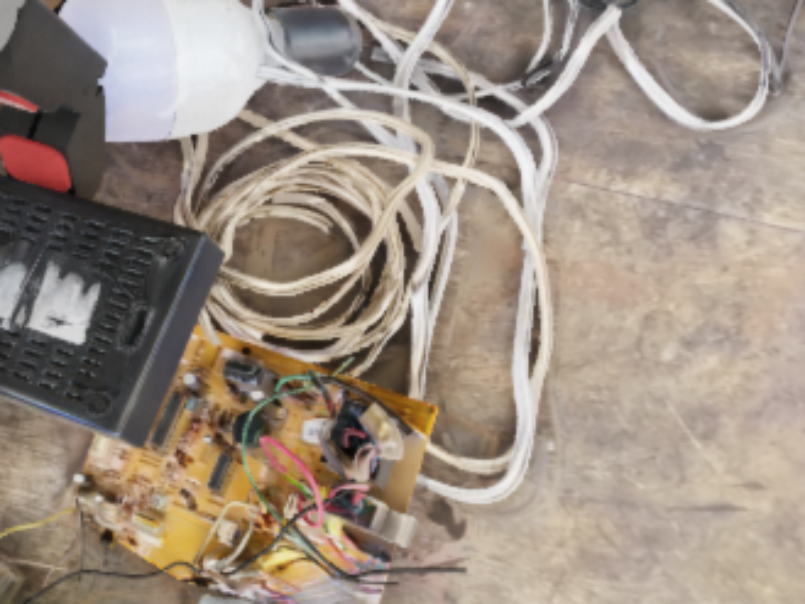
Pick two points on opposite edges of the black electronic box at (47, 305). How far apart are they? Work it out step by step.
Physical size ≈ 9.5 cm
Edge pixels: (12, 403), (87, 199)
Size in pixels = √((87 - 12)² + (403 - 199)²) = 217 px
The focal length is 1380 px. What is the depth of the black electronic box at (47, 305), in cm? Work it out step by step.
Depth = focal length × physical size / size in pixels = 1380 × 9.5 / 217 = 60.4 cm
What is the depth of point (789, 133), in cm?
72.2
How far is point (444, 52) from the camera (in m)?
0.733
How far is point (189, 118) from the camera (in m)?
0.681
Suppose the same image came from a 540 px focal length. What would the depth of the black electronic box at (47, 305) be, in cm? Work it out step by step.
Depth = focal length × physical size / size in pixels = 540 × 9.5 / 217 = 23.6 cm
